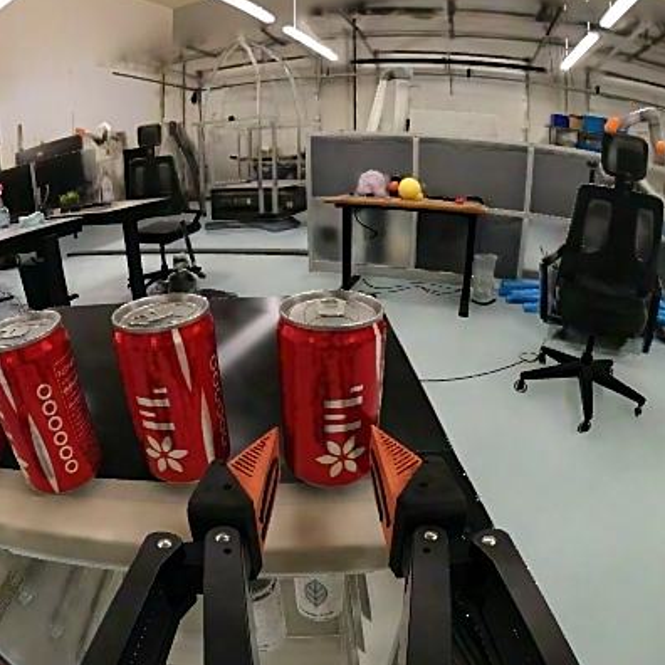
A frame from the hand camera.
> on the wrist cam picture how far up or down is the spot at (x=311, y=460) from where the fingers aim
Use centimetres.
1.7 centimetres down relative to the gripper axis.
> For the TCP to reach the spot at (x=316, y=607), what translation is needed in the TCP frame? Use centimetres.
The spot at (x=316, y=607) is 0.6 centimetres to the left, 36.6 centimetres down and 19.9 centimetres forward.
> What's the distance between the gripper's fingertips and the spot at (x=286, y=442)? Use centimetres.
The gap is 4.4 centimetres.
> How far should the hand move laterally to line up with the spot at (x=311, y=460)? Use centimetres.
0.7 centimetres to the left, roughly.
> What is the depth gap between the gripper fingertips and the spot at (x=311, y=460), along the approach direction only? Use centimetres.
Around 2.3 centimetres to go.
